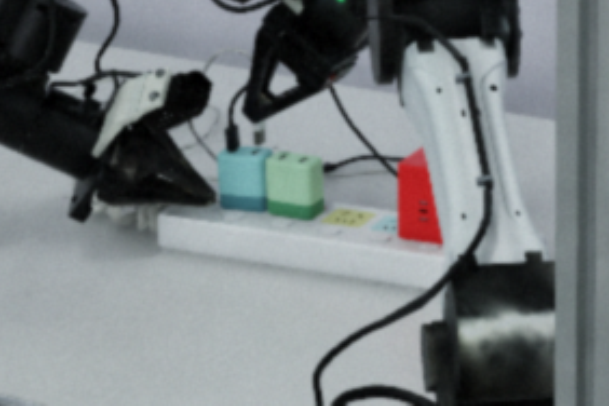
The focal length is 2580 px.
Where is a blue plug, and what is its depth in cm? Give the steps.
Location: (236, 178)
Endpoints: (245, 146), (245, 211)
Apparent span = 211 − 146 = 65 px
Actual span ≈ 5.0 cm
Distance from the camera = focal length × actual span ÷ apparent span = 2580 × 5.0 ÷ 65 = 198.5 cm
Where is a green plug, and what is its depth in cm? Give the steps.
Location: (305, 191)
Endpoints: (294, 153), (294, 218)
Apparent span = 218 − 153 = 65 px
Actual span ≈ 5.0 cm
Distance from the camera = focal length × actual span ÷ apparent span = 2580 × 5.0 ÷ 65 = 198.5 cm
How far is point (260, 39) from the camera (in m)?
1.95
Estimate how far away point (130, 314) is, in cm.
188.9
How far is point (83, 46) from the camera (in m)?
2.55
